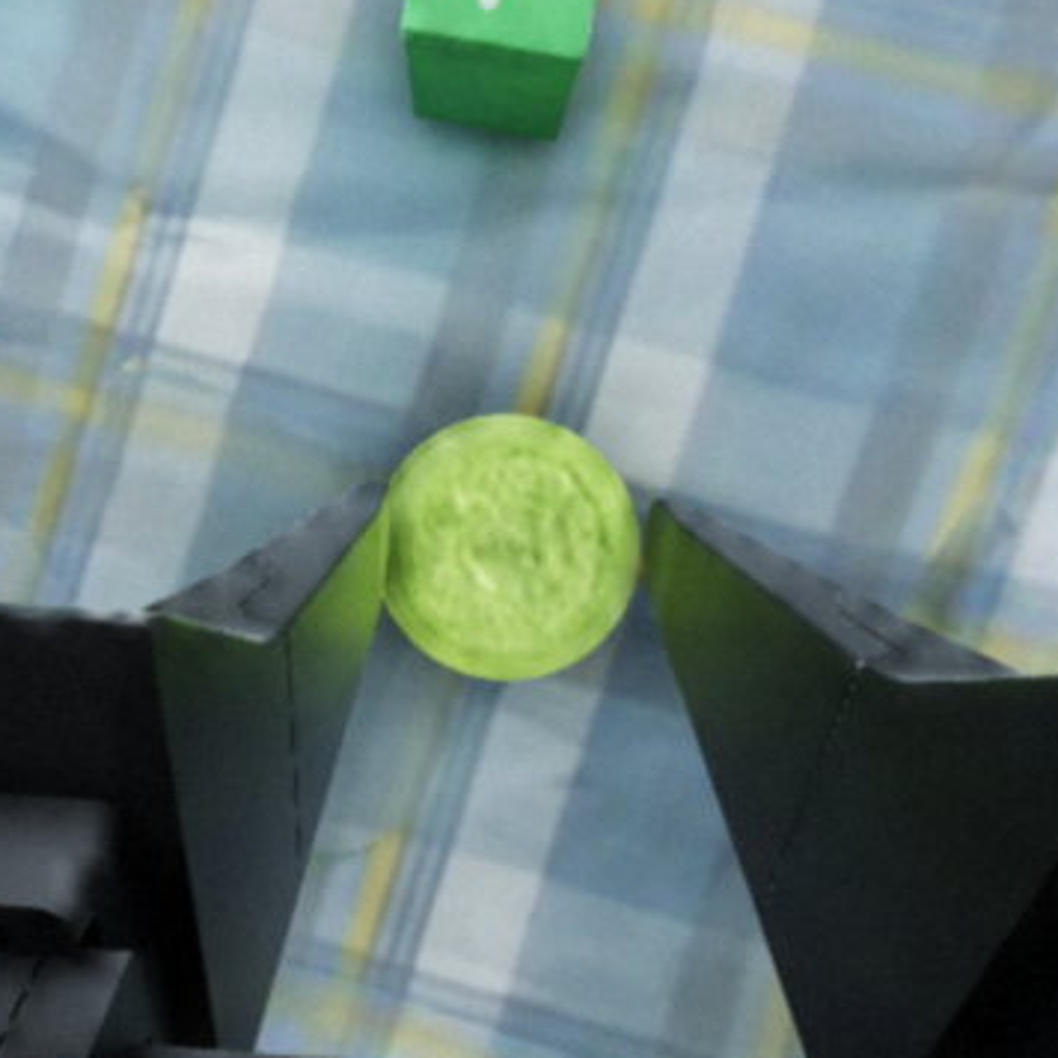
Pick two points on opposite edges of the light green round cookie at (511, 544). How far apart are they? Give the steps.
Physical size ≈ 4.4 cm
Endpoints: (511, 416), (511, 679)
Size in the image = 679 − 416 = 263 px
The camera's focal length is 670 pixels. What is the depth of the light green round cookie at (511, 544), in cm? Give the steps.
Depth = focal length × physical size ÷ size in the image = 670 × 4.4 ÷ 263 = 11.2 cm
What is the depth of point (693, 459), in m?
0.14
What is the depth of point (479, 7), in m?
0.11
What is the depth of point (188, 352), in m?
0.14
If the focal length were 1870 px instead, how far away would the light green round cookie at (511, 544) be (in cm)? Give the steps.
Depth = focal length × physical size ÷ size in the image = 1870 × 4.4 ÷ 263 = 31.3 cm
